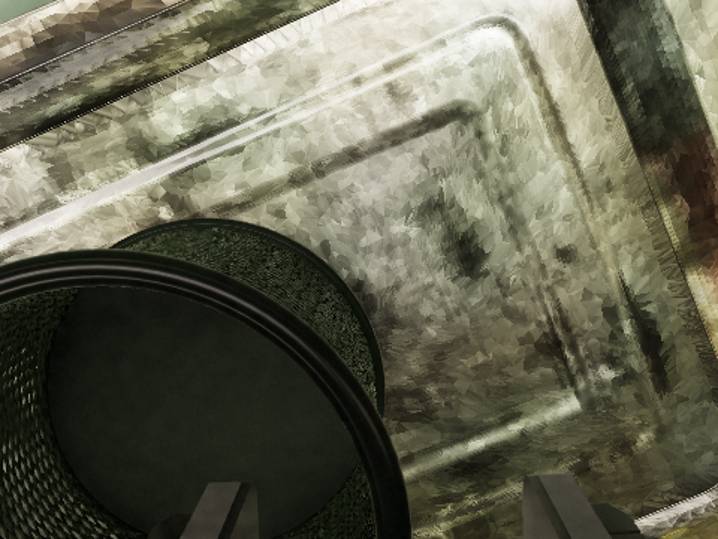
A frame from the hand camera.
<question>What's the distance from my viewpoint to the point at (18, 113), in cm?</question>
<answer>22.6 cm or so.</answer>
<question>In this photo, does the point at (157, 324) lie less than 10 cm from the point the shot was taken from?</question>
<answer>No.</answer>
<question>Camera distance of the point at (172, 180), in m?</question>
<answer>The depth is 0.235 m.</answer>
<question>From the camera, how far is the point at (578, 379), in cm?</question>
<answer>The camera is 24.0 cm from the point at (578, 379).</answer>
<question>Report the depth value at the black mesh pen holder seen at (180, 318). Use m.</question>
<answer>About 0.236 m from the camera.</answer>
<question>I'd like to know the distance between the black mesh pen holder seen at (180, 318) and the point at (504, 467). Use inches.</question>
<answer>Around 3.4 in.</answer>
